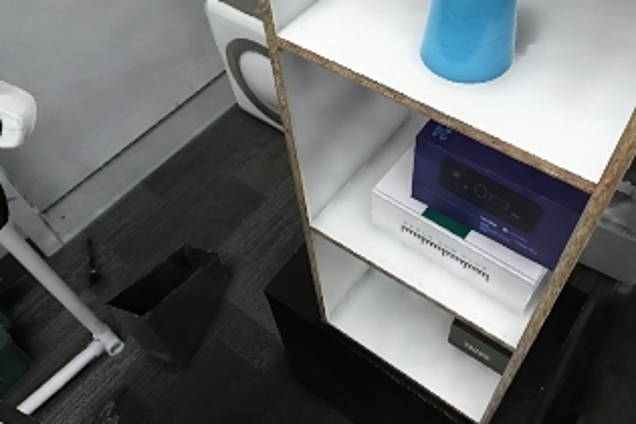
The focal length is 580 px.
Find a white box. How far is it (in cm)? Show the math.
Location: (469, 263)
Edge pixels: (385, 175), (523, 308)
Apparent size = sqrt((523 - 385)**2 + (308 - 175)**2) = 192 px
Actual size ~ 21.6 cm
Depth = focal length * actual size / apparent size = 580 * 21.6 / 192 = 65.2 cm
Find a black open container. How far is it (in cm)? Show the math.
Location: (174, 301)
Edge pixels: (137, 342), (222, 266)
Apparent size = sqrt((222 - 137)**2 + (342 - 266)**2) = 114 px
Actual size ~ 26.3 cm
Depth = focal length * actual size / apparent size = 580 * 26.3 / 114 = 133.8 cm
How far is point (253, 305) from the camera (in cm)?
153.7
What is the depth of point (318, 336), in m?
1.026
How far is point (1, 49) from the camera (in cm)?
138.8
